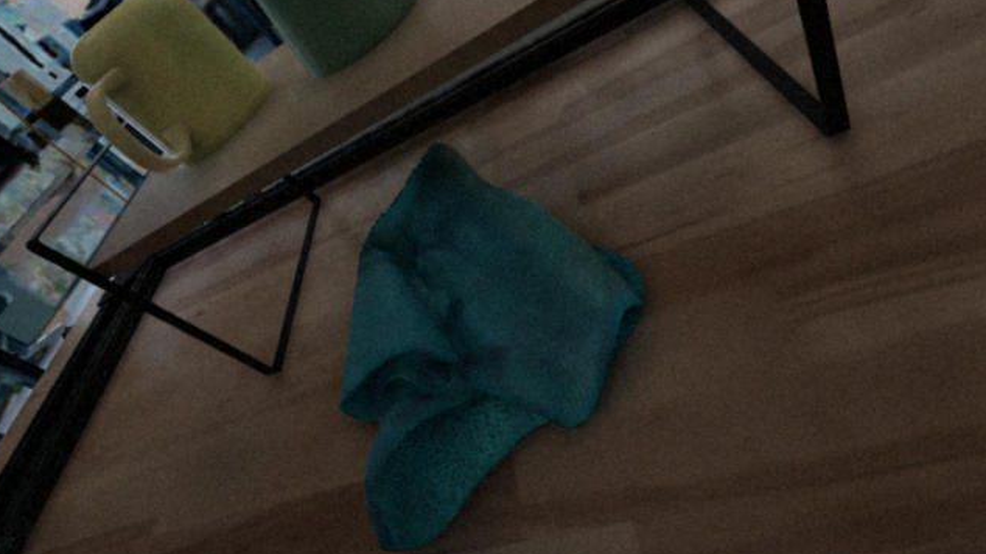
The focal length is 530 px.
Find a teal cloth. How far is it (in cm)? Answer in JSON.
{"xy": [433, 327], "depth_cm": 29.0}
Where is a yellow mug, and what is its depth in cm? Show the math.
Pixel: (143, 58)
Opposite edges: (105, 138), (215, 28)
Span in the image = sqrt((215 - 105)^2 + (138 - 28)^2) = 156 px
Real span ≈ 9.5 cm
Depth = focal length * real span / span in the image = 530 * 9.5 / 156 = 32.3 cm
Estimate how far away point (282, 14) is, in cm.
28.6
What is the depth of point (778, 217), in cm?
25.9
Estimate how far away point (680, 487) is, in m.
0.208
